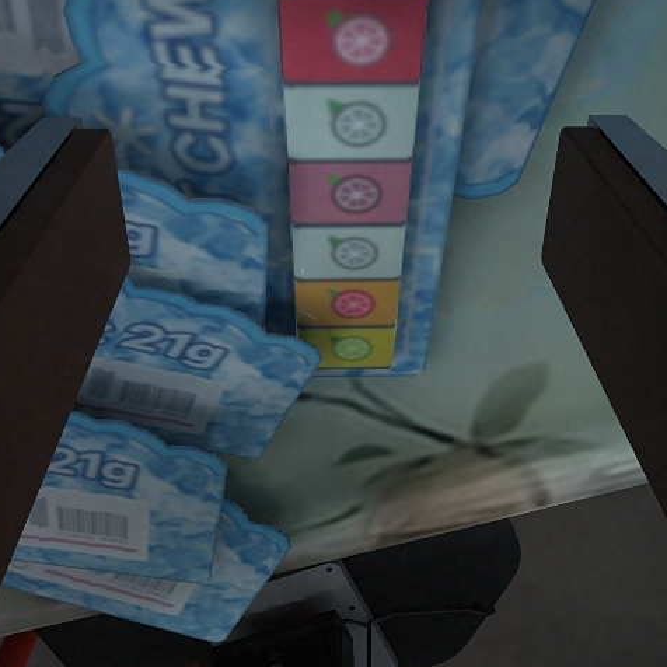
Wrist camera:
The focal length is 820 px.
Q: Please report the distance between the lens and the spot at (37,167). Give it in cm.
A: 6.9cm
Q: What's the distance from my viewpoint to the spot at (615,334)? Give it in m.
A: 0.065m
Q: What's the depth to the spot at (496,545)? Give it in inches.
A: 32.9in
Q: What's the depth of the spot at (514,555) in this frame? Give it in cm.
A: 84.3cm
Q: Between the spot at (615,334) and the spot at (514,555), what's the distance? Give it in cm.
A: 82.8cm
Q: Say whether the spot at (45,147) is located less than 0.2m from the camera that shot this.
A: yep
